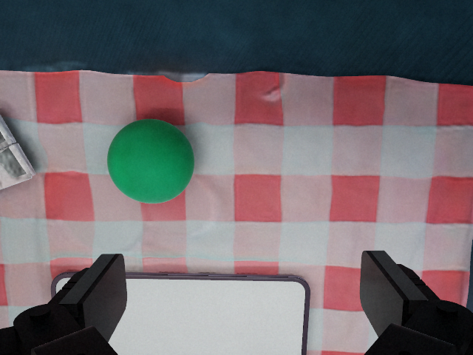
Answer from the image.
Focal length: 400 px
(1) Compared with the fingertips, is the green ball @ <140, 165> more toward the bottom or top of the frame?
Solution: top
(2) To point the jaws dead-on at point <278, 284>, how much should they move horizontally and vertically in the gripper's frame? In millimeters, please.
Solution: 32mm right, then 100mm down
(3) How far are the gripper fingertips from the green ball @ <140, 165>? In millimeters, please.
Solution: 144mm
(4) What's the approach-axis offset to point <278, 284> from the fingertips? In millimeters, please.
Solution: 182mm
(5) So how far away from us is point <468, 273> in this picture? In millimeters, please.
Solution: 344mm
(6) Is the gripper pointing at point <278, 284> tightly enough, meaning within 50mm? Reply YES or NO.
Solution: NO
